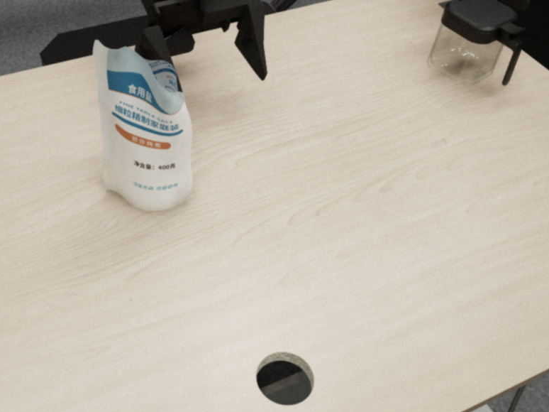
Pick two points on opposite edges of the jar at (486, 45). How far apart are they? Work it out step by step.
True size ≈ 10.3 cm
Edge pixels: (438, 29), (519, 56)
Size in pixels = √((519 - 438)² + (56 - 29)²) = 85 px
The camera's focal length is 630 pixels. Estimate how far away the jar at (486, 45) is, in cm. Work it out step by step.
Depth = focal length · true size / size in pixels = 630 · 10.3 / 85 = 76.3 cm
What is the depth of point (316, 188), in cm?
69.3
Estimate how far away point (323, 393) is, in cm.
53.6
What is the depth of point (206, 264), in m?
0.620
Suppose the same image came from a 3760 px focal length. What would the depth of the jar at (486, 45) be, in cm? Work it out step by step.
Depth = focal length · true size / size in pixels = 3760 · 10.3 / 85 = 455.6 cm
